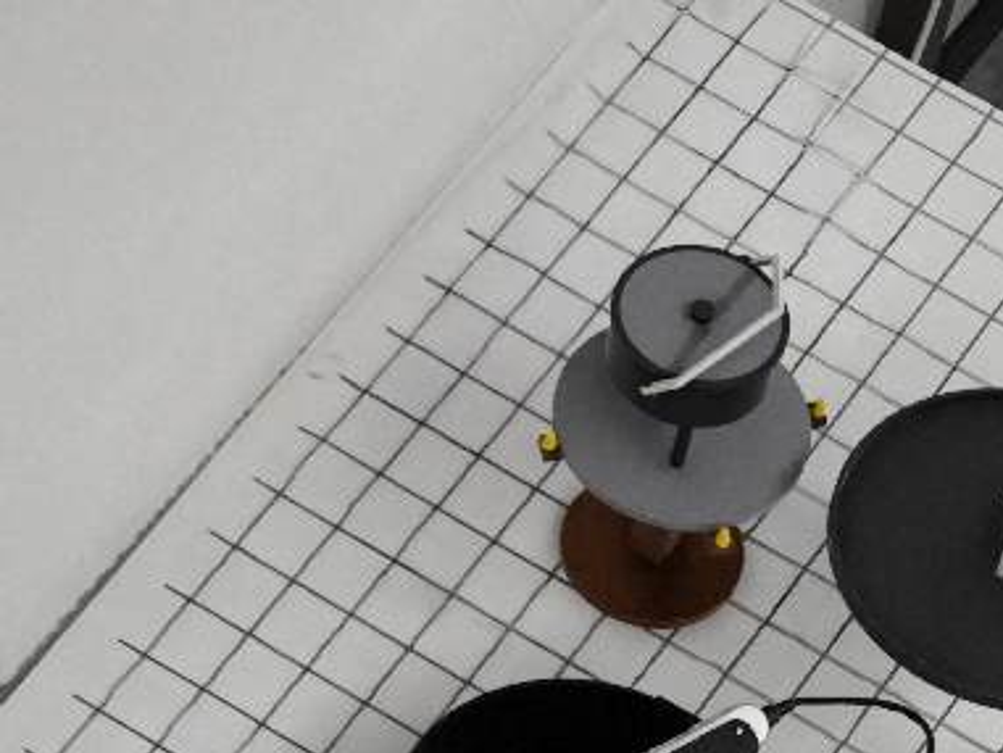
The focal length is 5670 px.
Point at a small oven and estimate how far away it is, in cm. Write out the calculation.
Position in the image: (693, 362)
Endpoints: (697, 245), (697, 429)
Apparent size = 429 - 245 = 184 px
Real size: about 10.7 cm
Depth = focal length * real size / apparent size = 5670 * 10.7 / 184 = 329.7 cm
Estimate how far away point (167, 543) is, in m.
3.290
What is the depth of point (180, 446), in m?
3.282
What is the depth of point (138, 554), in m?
3.282
